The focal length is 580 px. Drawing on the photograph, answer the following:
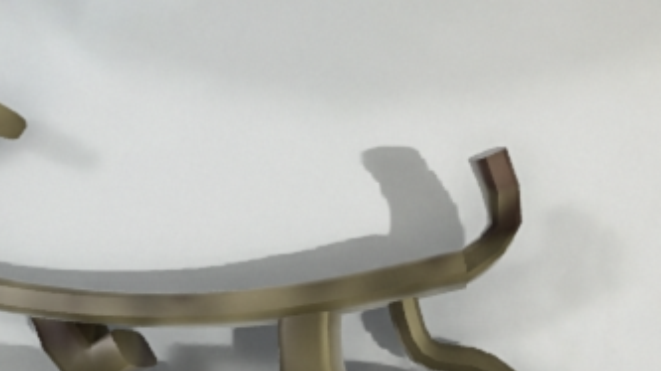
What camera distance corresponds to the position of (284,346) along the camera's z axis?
0.341 feet

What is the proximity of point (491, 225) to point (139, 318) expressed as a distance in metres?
0.065

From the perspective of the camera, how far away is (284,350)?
10.4 cm

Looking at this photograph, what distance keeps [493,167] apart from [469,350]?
0.036 m

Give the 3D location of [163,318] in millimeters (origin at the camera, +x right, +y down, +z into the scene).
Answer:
(-30, 24, 107)

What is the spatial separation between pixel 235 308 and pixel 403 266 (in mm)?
31

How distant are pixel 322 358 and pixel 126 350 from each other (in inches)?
1.55

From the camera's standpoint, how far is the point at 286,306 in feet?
0.337

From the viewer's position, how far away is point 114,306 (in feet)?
0.356

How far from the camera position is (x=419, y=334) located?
0.106 m

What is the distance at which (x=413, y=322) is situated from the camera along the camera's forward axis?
10.6cm

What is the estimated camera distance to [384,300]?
10.3 centimetres

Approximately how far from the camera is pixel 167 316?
10.6cm

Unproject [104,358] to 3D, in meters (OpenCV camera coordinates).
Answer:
(-0.042, 0.033, 0.111)

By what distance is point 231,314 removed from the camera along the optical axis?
0.104 metres

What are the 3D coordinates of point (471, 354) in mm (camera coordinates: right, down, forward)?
(27, 32, 105)
